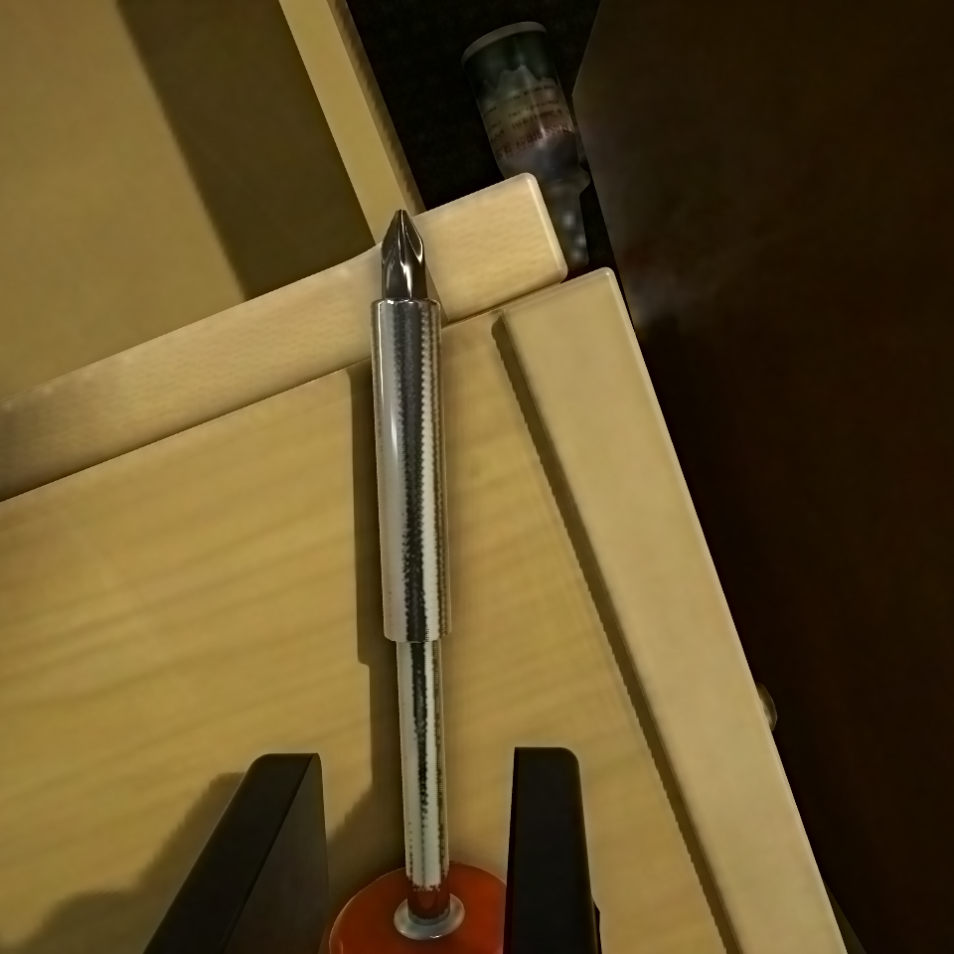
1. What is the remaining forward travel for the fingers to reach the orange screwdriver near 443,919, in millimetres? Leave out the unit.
21
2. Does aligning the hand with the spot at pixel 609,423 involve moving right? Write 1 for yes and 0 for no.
1
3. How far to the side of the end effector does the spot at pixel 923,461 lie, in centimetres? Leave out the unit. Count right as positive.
+14.1
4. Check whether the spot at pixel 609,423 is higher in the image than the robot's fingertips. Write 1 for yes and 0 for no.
1
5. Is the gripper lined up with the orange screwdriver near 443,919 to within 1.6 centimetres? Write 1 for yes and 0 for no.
0
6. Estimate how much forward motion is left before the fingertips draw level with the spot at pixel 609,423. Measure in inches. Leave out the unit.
1.4
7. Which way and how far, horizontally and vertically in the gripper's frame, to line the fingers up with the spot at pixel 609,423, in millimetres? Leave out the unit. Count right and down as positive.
+25, -42
